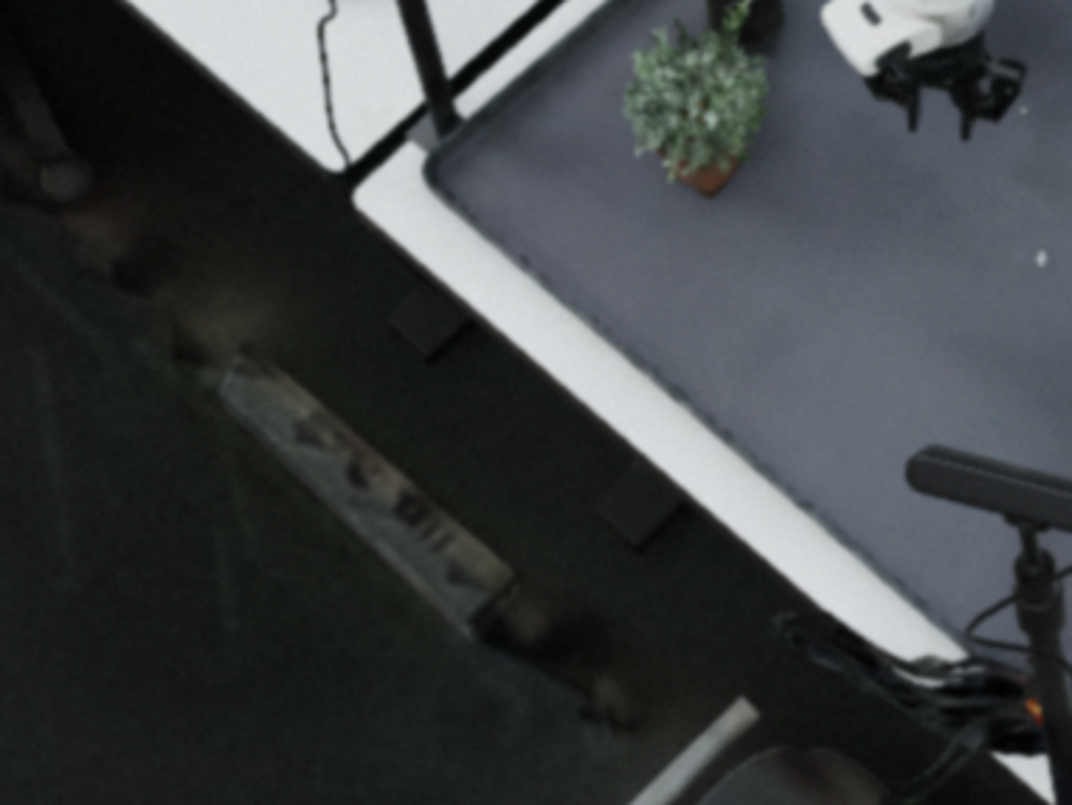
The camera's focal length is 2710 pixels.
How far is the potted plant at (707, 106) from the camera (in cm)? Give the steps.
Actual size ≈ 12.2 cm
Opposite edges: (633, 131), (767, 86)
Apparent size = √((767 - 633)² + (131 - 86)²) = 141 px
Distance from the camera = focal length · actual size / apparent size = 2710 · 12.2 / 141 = 234.5 cm
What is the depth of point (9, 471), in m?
3.084
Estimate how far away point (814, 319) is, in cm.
236.0
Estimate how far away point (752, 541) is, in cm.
227.4
